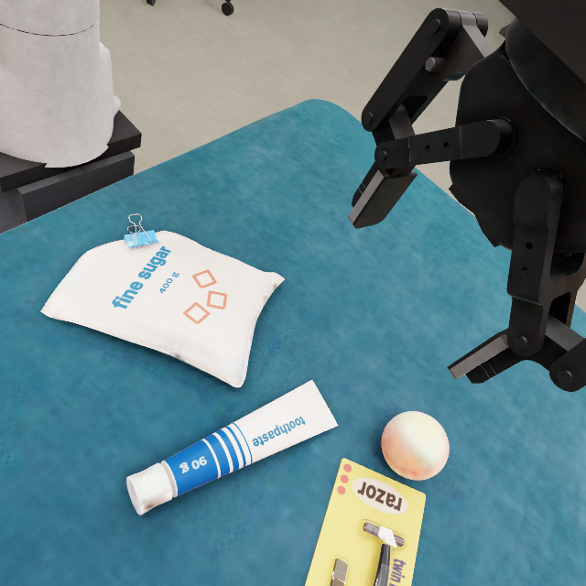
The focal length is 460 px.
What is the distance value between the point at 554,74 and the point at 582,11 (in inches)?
1.88

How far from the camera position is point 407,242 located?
0.66 m

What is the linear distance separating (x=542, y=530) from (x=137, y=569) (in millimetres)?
407

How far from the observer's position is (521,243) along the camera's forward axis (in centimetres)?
16.1

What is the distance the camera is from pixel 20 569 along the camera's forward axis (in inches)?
12.74

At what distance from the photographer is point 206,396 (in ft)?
1.43

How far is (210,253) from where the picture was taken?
488 millimetres

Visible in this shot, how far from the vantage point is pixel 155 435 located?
1.317ft

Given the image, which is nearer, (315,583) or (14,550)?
(14,550)

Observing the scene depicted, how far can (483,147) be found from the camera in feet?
0.53

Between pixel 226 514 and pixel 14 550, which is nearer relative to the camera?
pixel 14 550

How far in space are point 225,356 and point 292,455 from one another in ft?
0.37

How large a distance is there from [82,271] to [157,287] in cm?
7.7

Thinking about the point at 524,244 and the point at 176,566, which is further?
the point at 176,566

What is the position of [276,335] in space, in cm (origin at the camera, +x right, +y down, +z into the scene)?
(-1.8, 4.6, 49.8)

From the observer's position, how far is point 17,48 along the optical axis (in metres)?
0.40

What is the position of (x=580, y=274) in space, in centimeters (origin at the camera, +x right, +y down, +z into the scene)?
(11.0, -0.7, 17.5)
